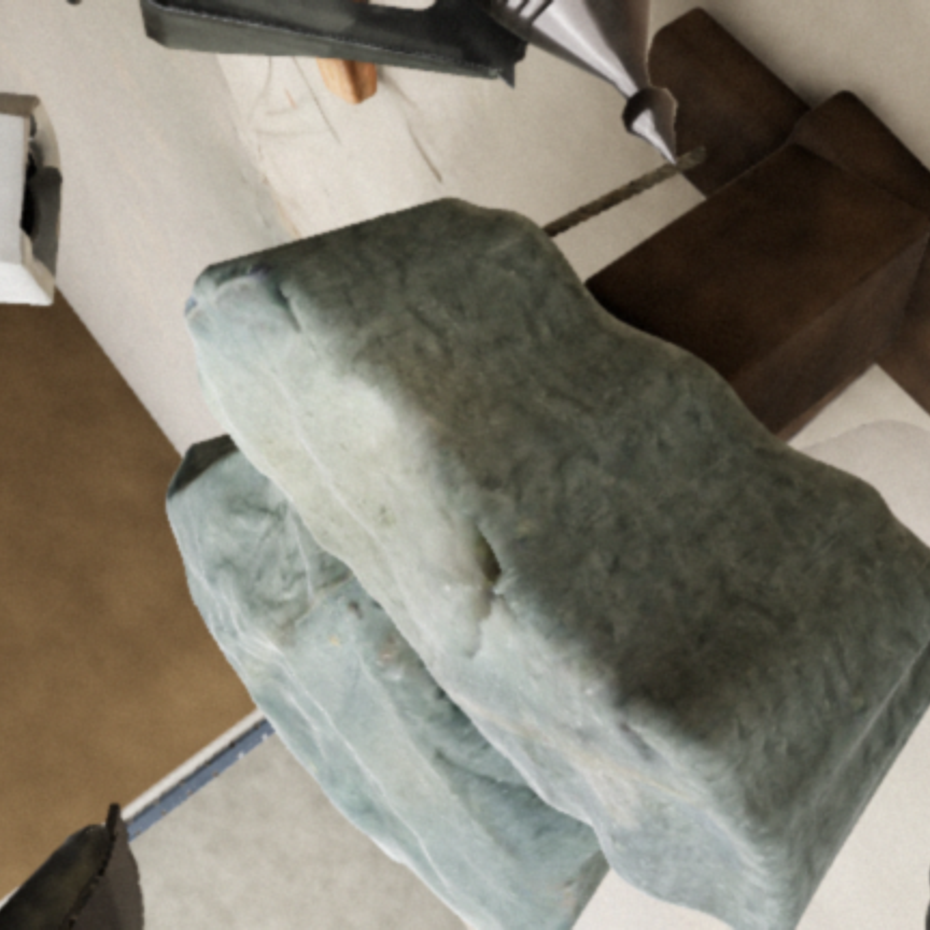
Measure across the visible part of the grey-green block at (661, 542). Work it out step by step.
True size ≈ 22.2 cm
Opposite edges: (483, 206), (833, 864)
Size in pixels = √((833 - 483)² + (864 - 206)²) = 745 px
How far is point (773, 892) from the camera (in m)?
0.299
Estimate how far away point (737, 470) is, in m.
0.339
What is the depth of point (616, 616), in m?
0.305
